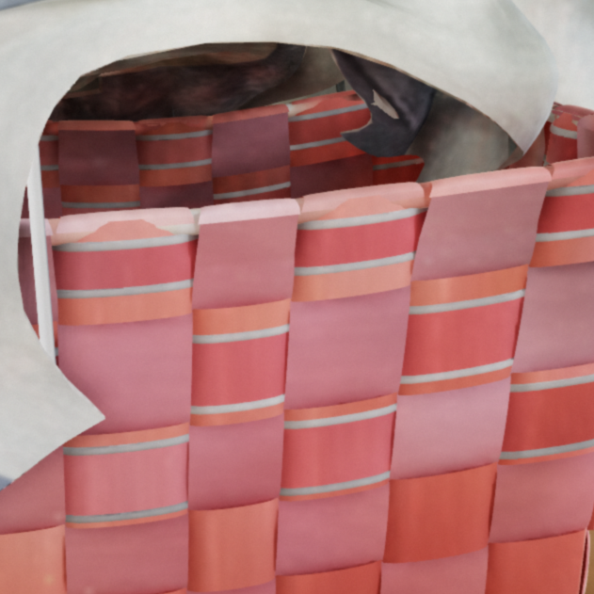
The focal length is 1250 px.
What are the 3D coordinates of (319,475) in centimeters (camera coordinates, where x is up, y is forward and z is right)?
(-2.5, 17.7, 0.3)

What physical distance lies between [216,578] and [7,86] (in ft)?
0.266

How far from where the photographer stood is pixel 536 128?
0.190 metres

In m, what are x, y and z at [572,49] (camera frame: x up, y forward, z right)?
(0.125, 0.628, 0.139)

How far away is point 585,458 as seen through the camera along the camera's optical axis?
187 millimetres

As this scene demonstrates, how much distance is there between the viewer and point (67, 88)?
0.448 feet

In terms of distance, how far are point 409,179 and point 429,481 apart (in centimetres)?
12.3

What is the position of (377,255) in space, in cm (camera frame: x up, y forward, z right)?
(0.5, 16.6, 1.1)

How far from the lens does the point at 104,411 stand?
16.7cm

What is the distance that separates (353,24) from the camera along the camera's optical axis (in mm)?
163

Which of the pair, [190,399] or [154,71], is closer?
[190,399]

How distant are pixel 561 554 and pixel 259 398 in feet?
0.181

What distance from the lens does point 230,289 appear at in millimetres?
164

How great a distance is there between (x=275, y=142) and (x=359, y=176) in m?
0.021

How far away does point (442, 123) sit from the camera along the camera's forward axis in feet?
0.736

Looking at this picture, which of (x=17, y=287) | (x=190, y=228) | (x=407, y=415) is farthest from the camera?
(x=407, y=415)

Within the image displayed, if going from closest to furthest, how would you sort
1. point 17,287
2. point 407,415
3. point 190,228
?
point 17,287, point 190,228, point 407,415

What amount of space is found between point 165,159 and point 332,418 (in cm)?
12.4

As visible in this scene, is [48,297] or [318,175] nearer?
[48,297]

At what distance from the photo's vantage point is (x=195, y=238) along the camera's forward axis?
0.525 feet

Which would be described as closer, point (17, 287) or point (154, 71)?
point (17, 287)

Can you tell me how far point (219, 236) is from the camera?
15.9cm
